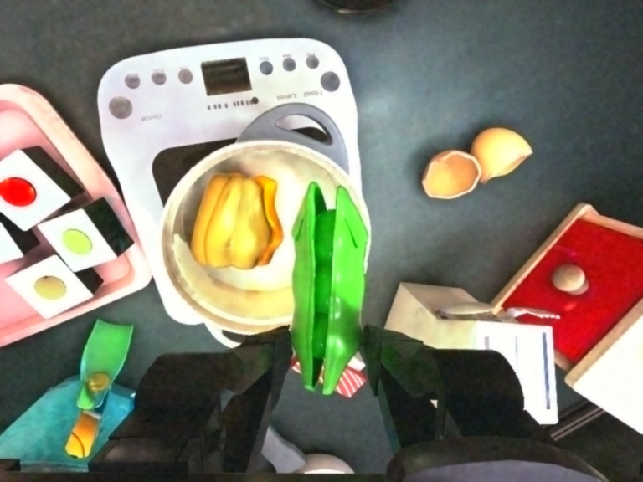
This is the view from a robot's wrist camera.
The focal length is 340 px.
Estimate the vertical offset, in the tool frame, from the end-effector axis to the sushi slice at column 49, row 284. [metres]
Go 0.012 m up.

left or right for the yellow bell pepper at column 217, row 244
Left for the yellow bell pepper at column 217, row 244.

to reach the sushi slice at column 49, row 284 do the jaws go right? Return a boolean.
false

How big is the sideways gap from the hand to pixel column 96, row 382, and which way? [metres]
Roughly 0.170 m left.

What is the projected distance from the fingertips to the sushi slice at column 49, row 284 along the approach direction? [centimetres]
The sushi slice at column 49, row 284: 7.0 cm.

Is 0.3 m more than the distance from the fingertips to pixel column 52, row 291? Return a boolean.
true

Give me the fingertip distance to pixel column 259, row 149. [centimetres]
10.0 cm.

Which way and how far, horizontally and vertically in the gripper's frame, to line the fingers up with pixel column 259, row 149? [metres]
The gripper should go 0.034 m left and 0.092 m up.

